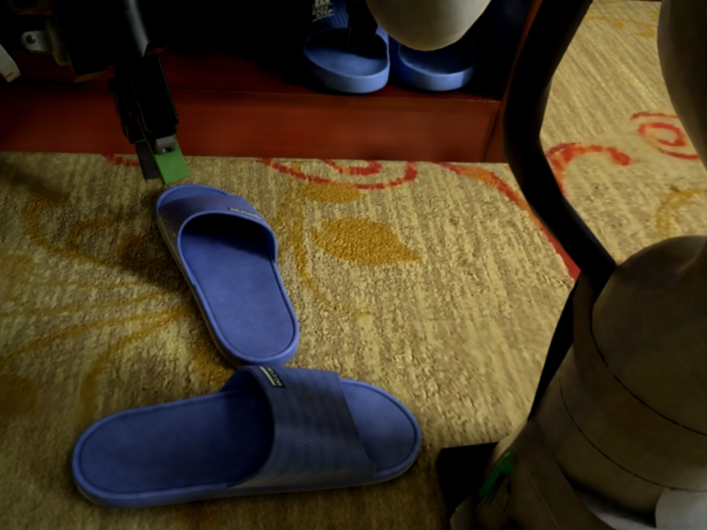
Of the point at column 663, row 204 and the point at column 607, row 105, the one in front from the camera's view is the point at column 663, row 204.
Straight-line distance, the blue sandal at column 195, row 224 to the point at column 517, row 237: 14 inches.
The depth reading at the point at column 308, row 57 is 30 inches.
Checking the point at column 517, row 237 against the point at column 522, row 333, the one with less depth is the point at column 522, row 333.
